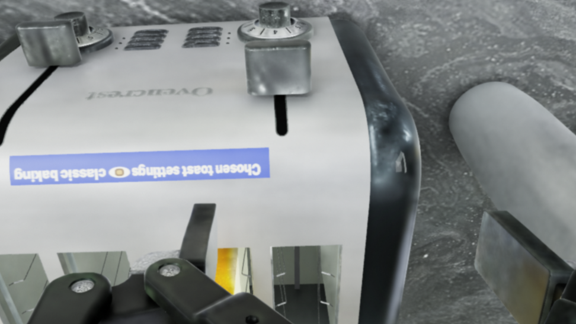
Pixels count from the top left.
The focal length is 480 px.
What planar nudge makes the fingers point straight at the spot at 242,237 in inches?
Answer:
left: 1.5 inches, then down: 1.8 inches
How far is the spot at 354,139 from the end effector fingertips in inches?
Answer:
2.6 inches
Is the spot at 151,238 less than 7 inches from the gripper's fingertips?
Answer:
yes
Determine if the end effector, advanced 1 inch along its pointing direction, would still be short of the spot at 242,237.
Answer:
yes
